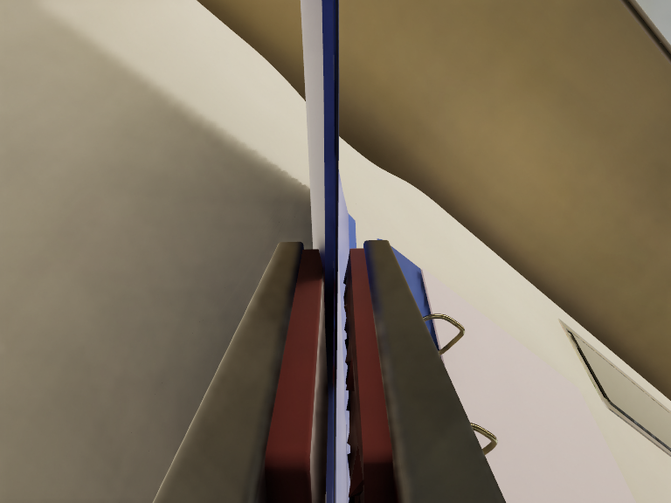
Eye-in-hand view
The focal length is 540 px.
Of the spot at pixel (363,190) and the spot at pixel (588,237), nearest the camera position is the spot at pixel (363,190).
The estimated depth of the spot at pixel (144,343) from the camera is 194 millimeters.
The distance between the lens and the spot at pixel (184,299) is 224 millimeters.
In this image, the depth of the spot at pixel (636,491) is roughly 447 millimeters.
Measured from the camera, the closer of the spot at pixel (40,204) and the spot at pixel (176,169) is the spot at pixel (40,204).
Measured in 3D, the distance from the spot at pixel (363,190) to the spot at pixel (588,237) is 380 millimeters.
